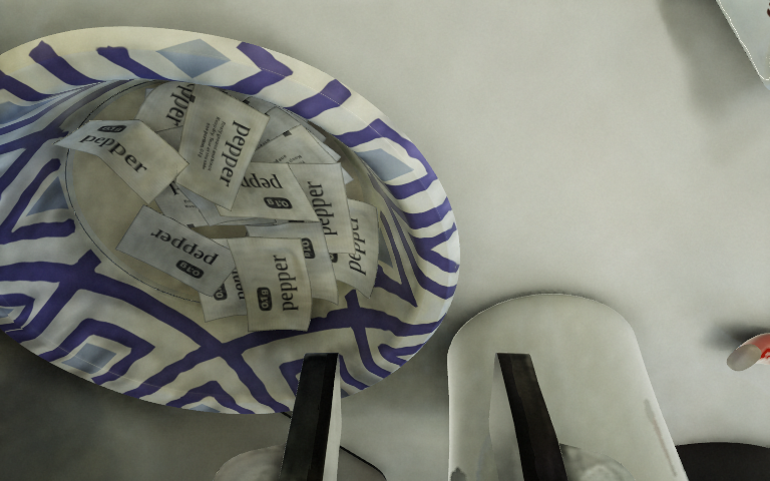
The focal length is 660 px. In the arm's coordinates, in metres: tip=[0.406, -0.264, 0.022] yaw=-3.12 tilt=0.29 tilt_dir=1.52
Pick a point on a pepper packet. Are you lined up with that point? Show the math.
Pepper packet: pixel (273, 262)
Going straight down, the gripper lands at: (412, 232)
Gap right in the picture ≈ -0.048 m
Gap up in the picture ≈ -0.040 m
Picture right, in the arm's axes = (cos(yaw), sin(yaw)) = (cos(-3.12), sin(-3.12)) = (-1.000, -0.022)
Picture up, in the arm's axes = (-sin(yaw), cos(yaw)) = (0.022, -1.000)
Move = gap right × picture right + gap up × picture up = -0.048 × (-1.000, -0.022) + (-0.040) × (0.022, -1.000) = (0.047, 0.041) m
New position = tip + move = (0.406, -0.264) + (0.047, 0.041) = (0.453, -0.223) m
Distance to move = √(0.047² + 0.041²) = 0.062 m
Lined up (within 0.02 m)? 0.062 ≥ 0.02, so no
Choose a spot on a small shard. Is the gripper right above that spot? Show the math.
Small shard: pixel (753, 355)
Going straight down, the gripper lands at: (412, 232)
Gap right in the picture ≈ 0.129 m
Gap up in the picture ≈ -0.079 m
Picture right, in the arm's axes = (cos(yaw), sin(yaw)) = (cos(-3.12), sin(-3.12)) = (-1.000, -0.022)
Picture up, in the arm's axes = (-sin(yaw), cos(yaw)) = (0.022, -1.000)
Move = gap right × picture right + gap up × picture up = 0.129 × (-1.000, -0.022) + (-0.079) × (0.022, -1.000) = (-0.131, 0.076) m
New position = tip + move = (0.406, -0.264) + (-0.131, 0.076) = (0.275, -0.188) m
Distance to move = √((-0.131)² + 0.076²) = 0.151 m
Lined up (within 0.02 m)? 0.151 ≥ 0.02, so no
